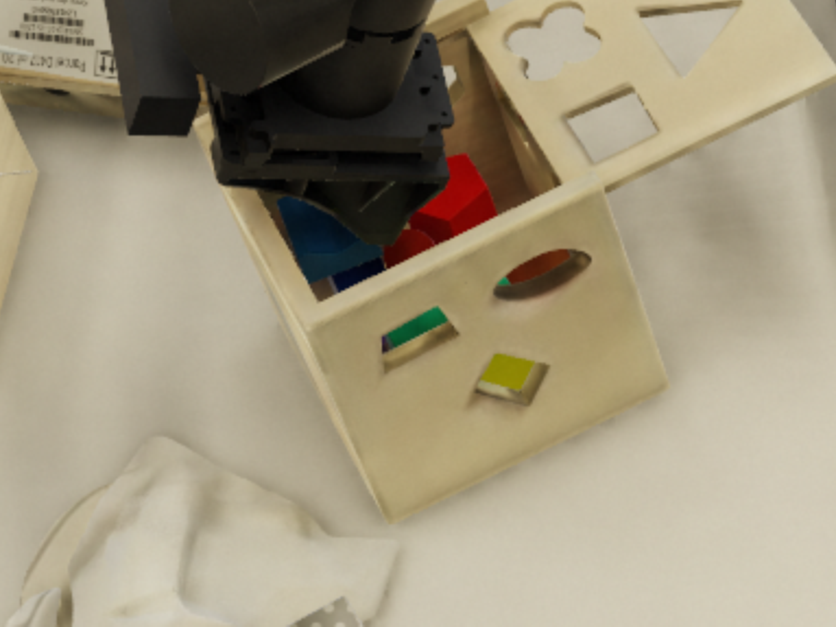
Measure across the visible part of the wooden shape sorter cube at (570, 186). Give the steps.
Actual size ≈ 26.1 cm
Opposite edges: (284, 330), (830, 56)
Apparent size = √((830 - 284)² + (330 - 56)²) = 611 px
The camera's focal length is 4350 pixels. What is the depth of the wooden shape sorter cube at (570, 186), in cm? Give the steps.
Distance from the camera = focal length × actual size / apparent size = 4350 × 26.1 / 611 = 185.8 cm
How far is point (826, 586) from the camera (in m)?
1.841
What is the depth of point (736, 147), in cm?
201.0
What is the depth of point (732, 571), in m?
1.858
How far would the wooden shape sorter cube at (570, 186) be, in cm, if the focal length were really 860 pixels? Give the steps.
Distance from the camera = focal length × actual size / apparent size = 860 × 26.1 / 611 = 36.7 cm
